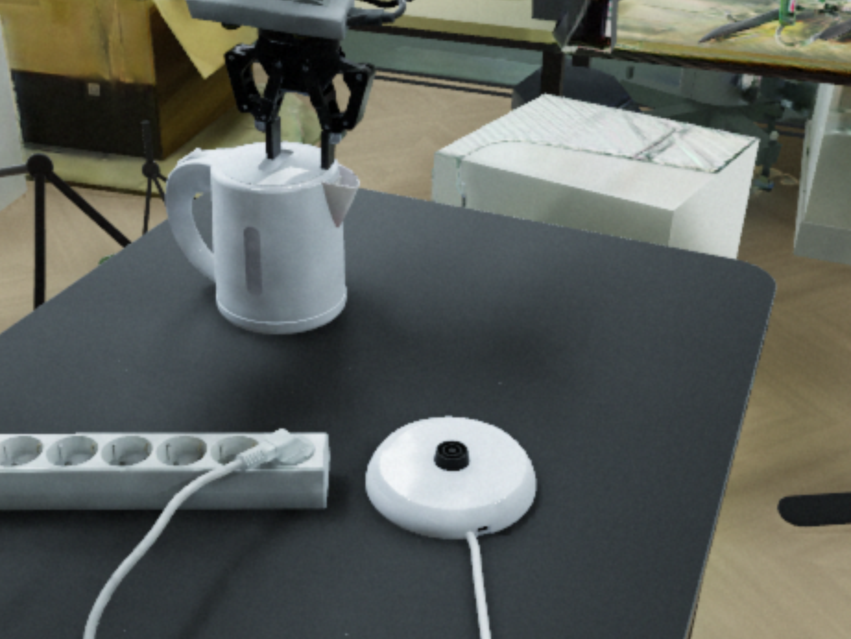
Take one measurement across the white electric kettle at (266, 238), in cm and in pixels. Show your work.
Actual span ≈ 17.9 cm
Edge pixels: (175, 238), (343, 238)
Apparent span = 343 - 175 = 168 px
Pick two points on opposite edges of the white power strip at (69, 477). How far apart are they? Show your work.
Actual span ≈ 6.0 cm
Edge pixels: (69, 434), (69, 509)
Apparent span = 509 - 434 = 75 px
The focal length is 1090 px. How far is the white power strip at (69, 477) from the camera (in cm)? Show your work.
Depth = focal length × actual span / apparent span = 1090 × 6.0 / 75 = 87.2 cm
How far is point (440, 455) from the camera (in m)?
0.870
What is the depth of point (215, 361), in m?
1.038
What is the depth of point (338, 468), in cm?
90.5
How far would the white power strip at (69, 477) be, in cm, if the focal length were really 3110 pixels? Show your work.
Depth = focal length × actual span / apparent span = 3110 × 6.0 / 75 = 248.8 cm
